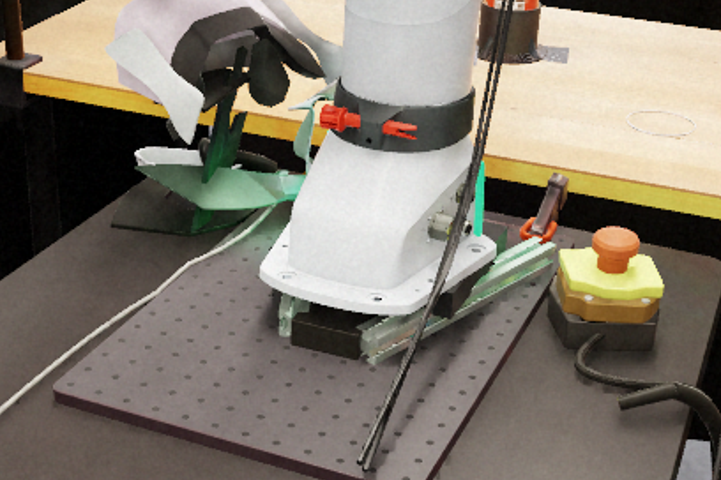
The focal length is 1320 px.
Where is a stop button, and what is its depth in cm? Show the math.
Position in the image: (617, 283)
Opposite edges: (602, 350), (609, 227)
Size in the image = √((609 - 602)² + (350 - 227)²) = 123 px
Actual size ≈ 10.5 cm
Depth = focal length × actual size / size in the image = 1320 × 10.5 / 123 = 112.7 cm
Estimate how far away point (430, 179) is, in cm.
107.3
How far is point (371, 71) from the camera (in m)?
1.064
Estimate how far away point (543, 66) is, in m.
1.728
